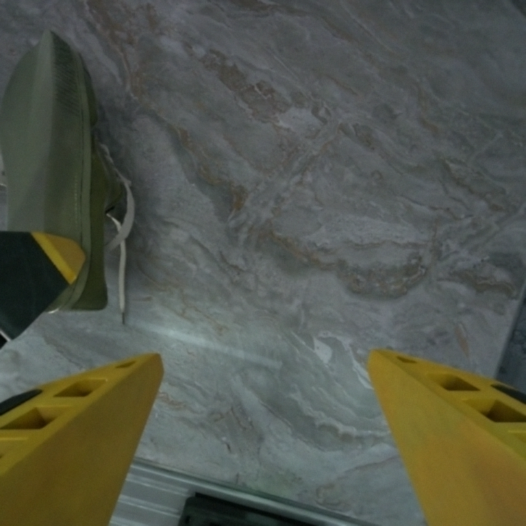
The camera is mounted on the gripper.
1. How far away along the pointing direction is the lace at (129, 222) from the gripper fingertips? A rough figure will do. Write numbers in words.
thirteen centimetres
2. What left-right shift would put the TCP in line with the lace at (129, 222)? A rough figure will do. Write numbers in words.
left thirteen centimetres
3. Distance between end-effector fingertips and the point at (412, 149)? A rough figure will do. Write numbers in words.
thirty-one centimetres
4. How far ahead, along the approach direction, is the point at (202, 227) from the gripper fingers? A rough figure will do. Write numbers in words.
eighteen centimetres
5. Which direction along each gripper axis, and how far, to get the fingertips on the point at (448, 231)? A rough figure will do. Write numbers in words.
right twenty-four centimetres / up two centimetres / forward eighteen centimetres
